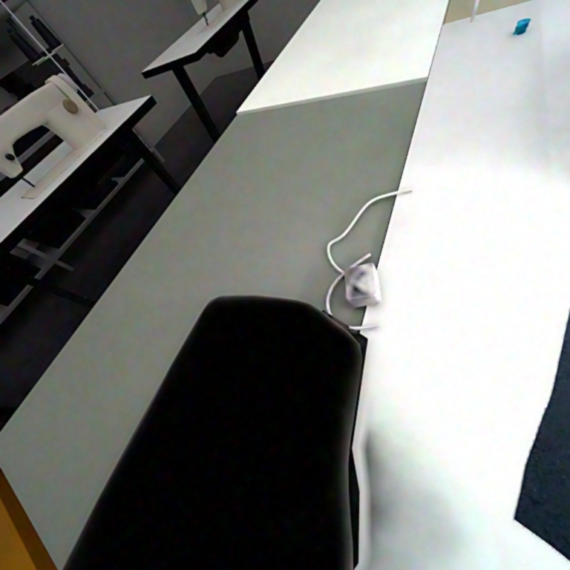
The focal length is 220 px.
which is nearer, the white charger at (x=358, y=277) or point (x=155, y=246)

white charger at (x=358, y=277)

Distance between point (x=87, y=510) and the white charger at (x=358, y=277) please
(in cm) Digits only.

46.4

What's the length of the vector from point (x=155, y=246) to point (x=372, y=248)? (in cm) Digits only.

47.8

What distance is point (x=120, y=121) from the camera at? (in cm) Digits only.

114.3

Along the viewing direction, how far away is point (x=372, y=248)? (in cm) Digits only.

34.1

